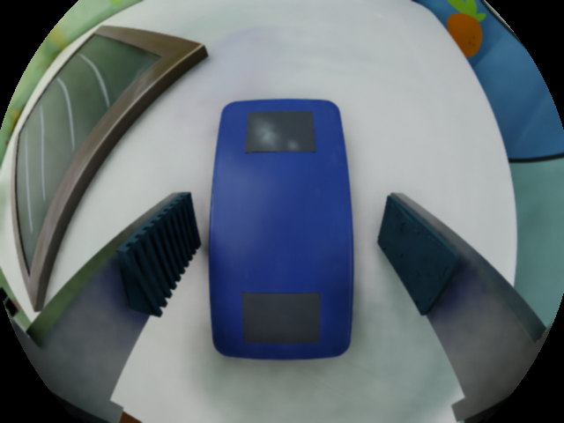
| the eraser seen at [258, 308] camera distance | 6.6cm |
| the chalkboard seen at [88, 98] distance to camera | 11.0cm |
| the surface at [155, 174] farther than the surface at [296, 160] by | 2.5cm |
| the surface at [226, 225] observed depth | 7.2cm |
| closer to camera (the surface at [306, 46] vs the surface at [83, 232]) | the surface at [83, 232] |
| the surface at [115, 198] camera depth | 10.0cm |
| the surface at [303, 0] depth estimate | 13.9cm |
